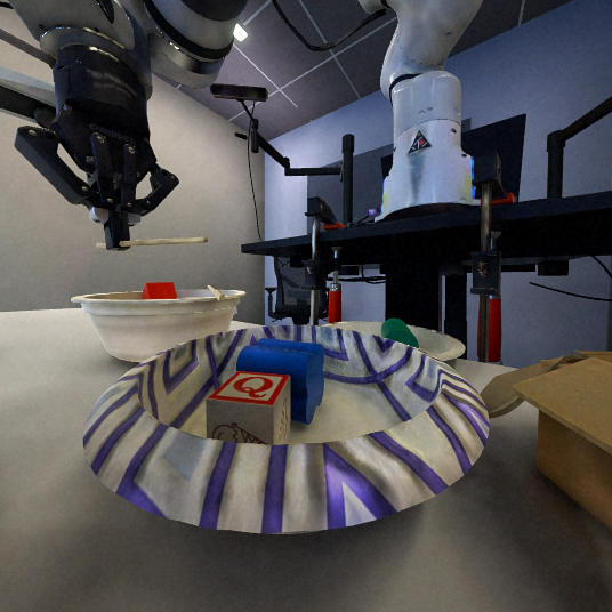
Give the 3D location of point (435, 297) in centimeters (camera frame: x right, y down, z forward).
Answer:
(18.3, -1.8, 33.4)

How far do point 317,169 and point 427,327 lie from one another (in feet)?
2.82

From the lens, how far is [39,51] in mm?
173

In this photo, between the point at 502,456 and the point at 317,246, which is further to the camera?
the point at 317,246

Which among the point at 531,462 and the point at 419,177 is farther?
the point at 419,177

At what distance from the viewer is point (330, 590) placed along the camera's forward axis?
67 millimetres

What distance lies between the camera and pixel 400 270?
0.36 metres

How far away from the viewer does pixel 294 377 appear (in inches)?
4.64

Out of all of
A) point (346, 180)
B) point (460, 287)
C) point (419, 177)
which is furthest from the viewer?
point (460, 287)

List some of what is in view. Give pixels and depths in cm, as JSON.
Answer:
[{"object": "patterned plate", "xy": [404, 437], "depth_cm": 6.0}]

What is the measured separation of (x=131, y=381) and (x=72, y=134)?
0.26 m

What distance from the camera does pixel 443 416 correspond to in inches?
2.75

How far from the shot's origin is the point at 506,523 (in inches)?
3.31

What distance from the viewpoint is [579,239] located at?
25.0cm

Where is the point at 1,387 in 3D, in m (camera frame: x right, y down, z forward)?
(-0.213, 0.054, 0.167)

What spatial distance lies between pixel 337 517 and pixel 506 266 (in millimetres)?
1150

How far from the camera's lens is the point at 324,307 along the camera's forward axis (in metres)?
2.05

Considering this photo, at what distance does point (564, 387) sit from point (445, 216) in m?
0.22
